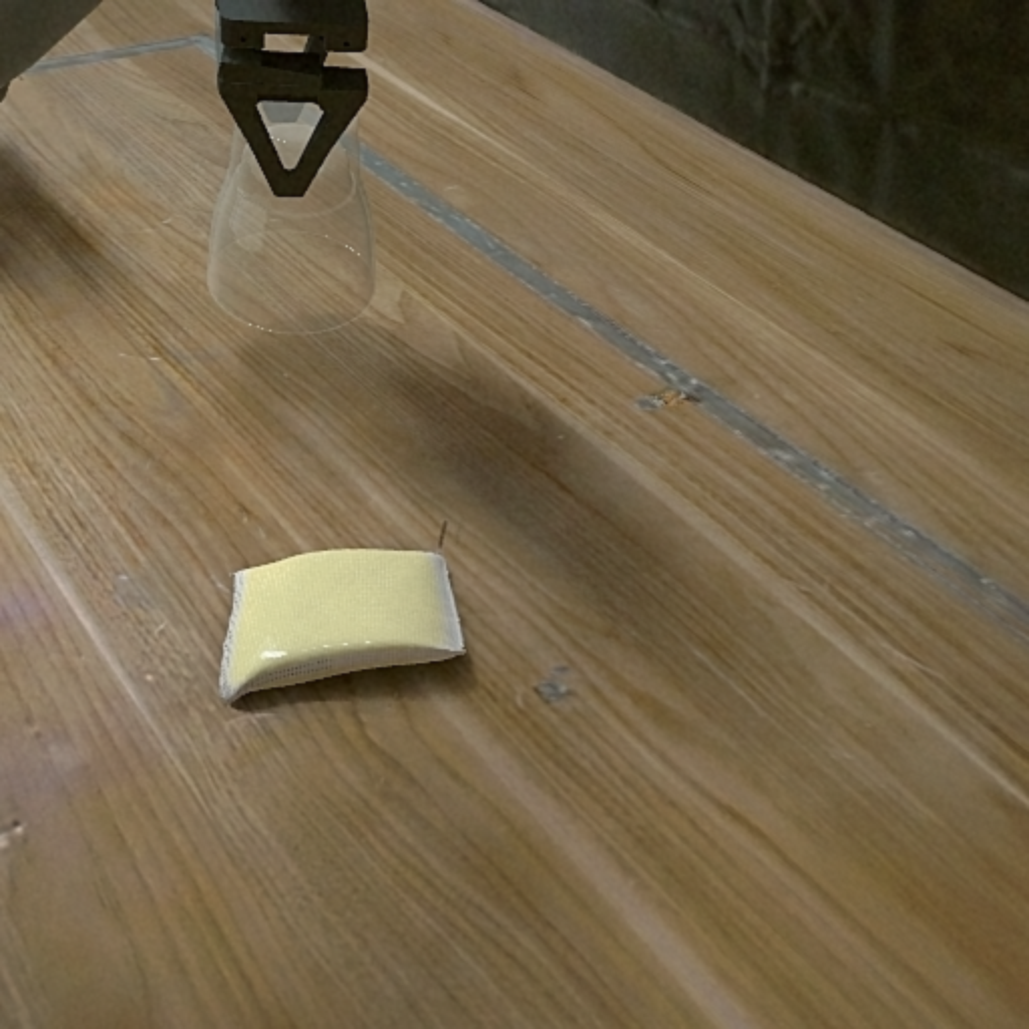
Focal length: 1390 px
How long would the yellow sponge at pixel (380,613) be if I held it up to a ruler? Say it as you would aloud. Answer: one hundred three millimetres
